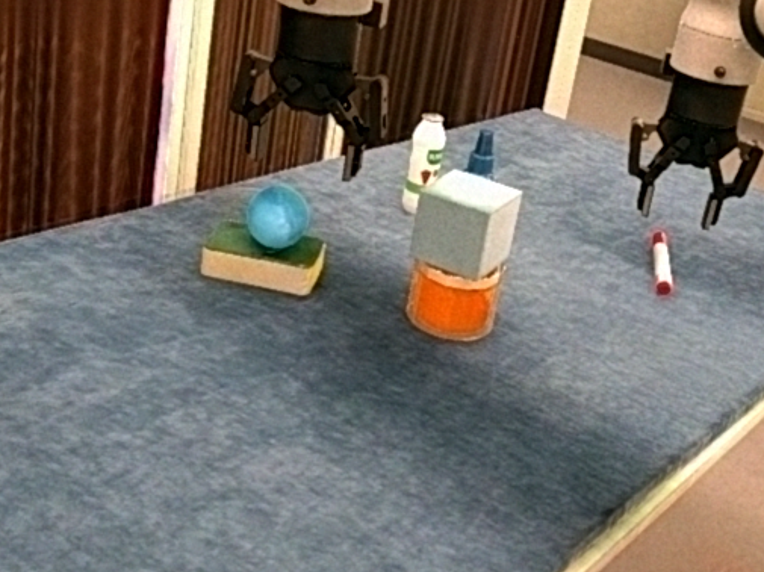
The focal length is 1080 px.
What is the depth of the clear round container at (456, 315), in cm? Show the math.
Real size ≈ 8.1 cm
Edges: (408, 300), (494, 315)
Size in the image = √((494 - 408)² + (315 - 300)²) = 87 px
Distance = focal length × real size / size in the image = 1080 × 8.1 / 87 = 100.6 cm
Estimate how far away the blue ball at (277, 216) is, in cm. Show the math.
Real size ≈ 6.0 cm
Edges: (277, 186), (277, 248)
Size in the image = 248 - 186 = 62 px
Distance = focal length × real size / size in the image = 1080 × 6.0 / 62 = 104.5 cm
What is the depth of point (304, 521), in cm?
74.4
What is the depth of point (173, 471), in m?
0.775
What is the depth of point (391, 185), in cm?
134.0
